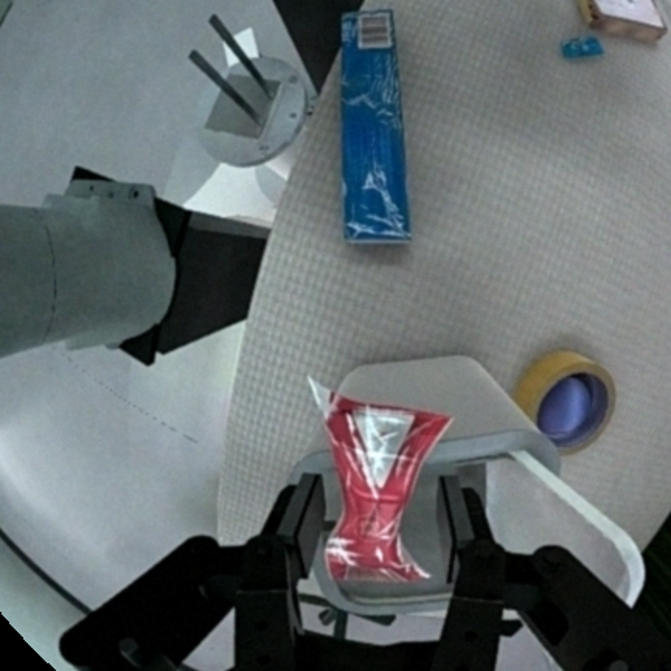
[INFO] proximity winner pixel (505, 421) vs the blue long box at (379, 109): pixel (505, 421)
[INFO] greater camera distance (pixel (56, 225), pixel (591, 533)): pixel (56, 225)
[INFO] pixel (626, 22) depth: 167 mm
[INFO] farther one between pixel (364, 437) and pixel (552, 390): pixel (552, 390)
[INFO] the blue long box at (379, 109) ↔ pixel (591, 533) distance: 296 mm
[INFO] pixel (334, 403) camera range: 124 mm
